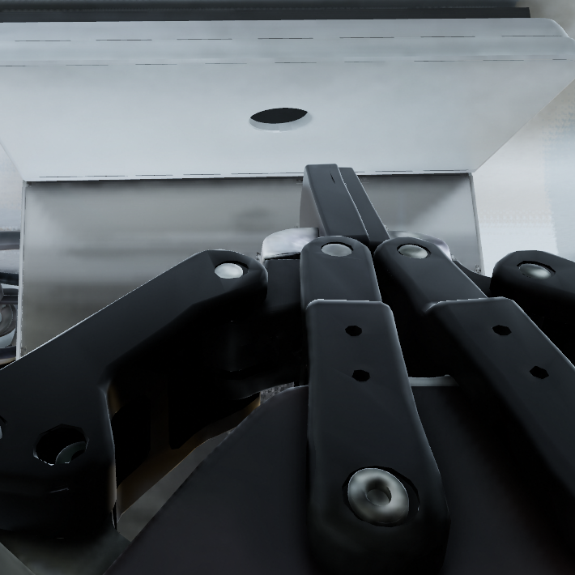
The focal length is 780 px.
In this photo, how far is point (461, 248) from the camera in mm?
309

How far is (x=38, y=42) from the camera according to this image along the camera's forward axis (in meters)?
0.199

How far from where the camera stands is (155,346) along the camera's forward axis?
103mm

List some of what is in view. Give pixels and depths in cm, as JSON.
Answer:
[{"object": "power cables", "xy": [11, 351], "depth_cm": 49.0}, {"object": "light grey slab", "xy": [336, 35], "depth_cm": 21.2}, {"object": "grey rectangular slab", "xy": [28, 121], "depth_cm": 23.3}]

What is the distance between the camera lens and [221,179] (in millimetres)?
300

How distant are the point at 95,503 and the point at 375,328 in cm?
4.0

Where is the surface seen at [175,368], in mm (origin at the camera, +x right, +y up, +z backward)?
(-18, -12, -121)

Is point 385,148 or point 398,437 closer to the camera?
point 398,437

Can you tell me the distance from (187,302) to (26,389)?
0.027 meters

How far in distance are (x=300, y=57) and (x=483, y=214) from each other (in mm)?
289

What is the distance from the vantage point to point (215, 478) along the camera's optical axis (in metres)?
0.086

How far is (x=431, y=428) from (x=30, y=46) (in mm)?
155

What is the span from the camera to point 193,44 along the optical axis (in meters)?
0.204

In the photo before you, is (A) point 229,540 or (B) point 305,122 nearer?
(A) point 229,540

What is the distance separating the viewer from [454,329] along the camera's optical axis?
104 millimetres

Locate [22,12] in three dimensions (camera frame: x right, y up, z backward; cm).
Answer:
(-7.6, 7.9, -21.3)

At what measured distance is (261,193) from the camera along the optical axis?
0.303m

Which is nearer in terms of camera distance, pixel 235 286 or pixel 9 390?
pixel 9 390
